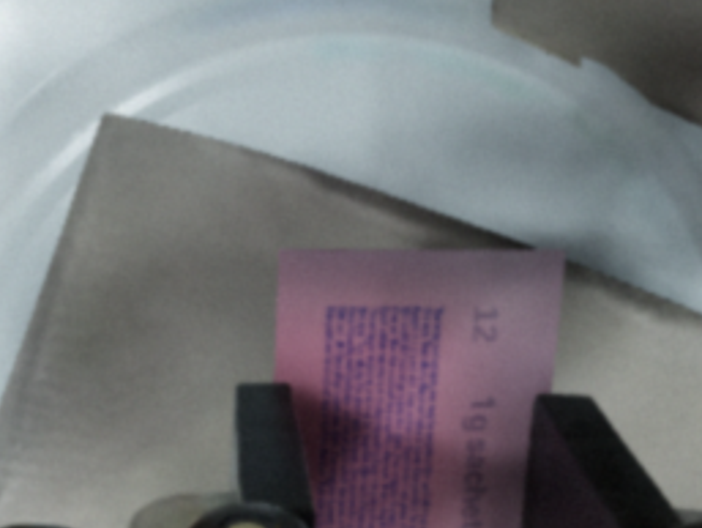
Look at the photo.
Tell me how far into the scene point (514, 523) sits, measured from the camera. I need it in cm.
~17.7 centimetres
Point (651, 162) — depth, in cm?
~22.4 centimetres
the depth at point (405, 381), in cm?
~16.8 centimetres
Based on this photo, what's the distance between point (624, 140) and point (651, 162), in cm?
~0.6 centimetres
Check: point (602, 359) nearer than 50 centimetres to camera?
Yes
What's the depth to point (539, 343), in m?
~0.170 metres
